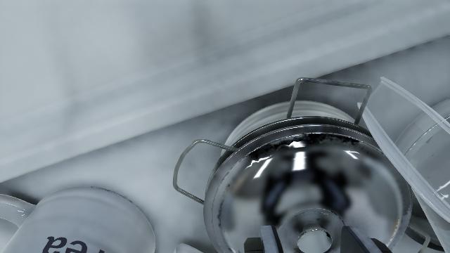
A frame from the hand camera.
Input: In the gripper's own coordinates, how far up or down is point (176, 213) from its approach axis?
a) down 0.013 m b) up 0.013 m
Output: a)
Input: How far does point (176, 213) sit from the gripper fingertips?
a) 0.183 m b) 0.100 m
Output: b)
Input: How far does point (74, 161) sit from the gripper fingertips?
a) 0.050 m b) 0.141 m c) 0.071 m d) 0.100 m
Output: b)
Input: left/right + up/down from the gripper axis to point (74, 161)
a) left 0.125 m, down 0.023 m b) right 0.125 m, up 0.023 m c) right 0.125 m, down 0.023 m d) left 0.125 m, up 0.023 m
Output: d)
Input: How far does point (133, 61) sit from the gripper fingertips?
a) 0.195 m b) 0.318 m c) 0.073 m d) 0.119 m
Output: d)
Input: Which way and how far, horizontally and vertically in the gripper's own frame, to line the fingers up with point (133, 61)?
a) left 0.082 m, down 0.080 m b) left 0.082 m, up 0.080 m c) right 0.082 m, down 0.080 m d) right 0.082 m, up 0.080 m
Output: b)
